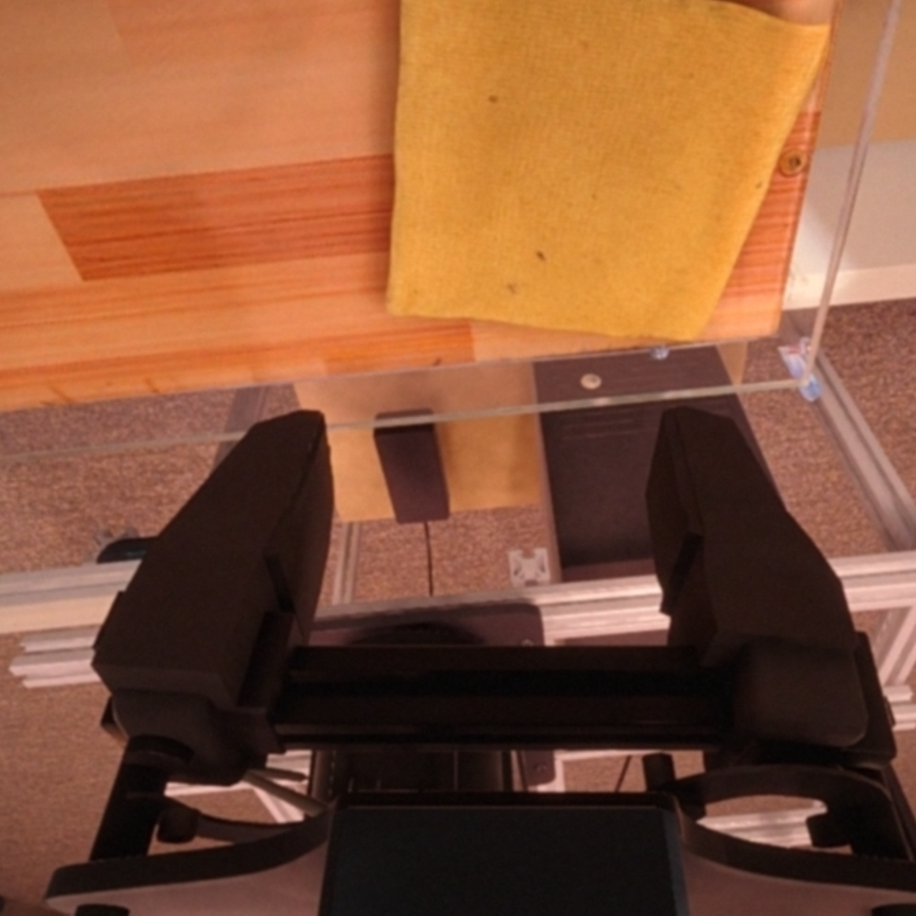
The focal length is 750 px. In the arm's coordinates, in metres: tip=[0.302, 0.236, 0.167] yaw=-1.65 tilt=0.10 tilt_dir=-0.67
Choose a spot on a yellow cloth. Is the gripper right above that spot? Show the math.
Yellow cloth: pixel (570, 178)
Going straight down, the gripper lands at: (484, 194)
Error right in the picture ≈ 0.024 m
Error up in the picture ≈ 0.004 m
Picture right, in the arm's axes = (cos(yaw), sin(yaw)) = (cos(-1.65), sin(-1.65)) = (-0.079, -0.997)
Picture up, in the arm's axes = (-sin(yaw), cos(yaw)) = (0.997, -0.079)
Move = error right · picture right + error up · picture up = 0.024 · (-0.079, -0.997) + 0.004 · (0.997, -0.079) = (0.002, -0.024) m
Target = tip + move = (0.302, 0.236) + (0.002, -0.024) = (0.304, 0.212) m
Distance to move = √(0.002² + (-0.024)²) = 0.024 m
Lined up (within 0.02 m)? 0.024 ≥ 0.02, so no
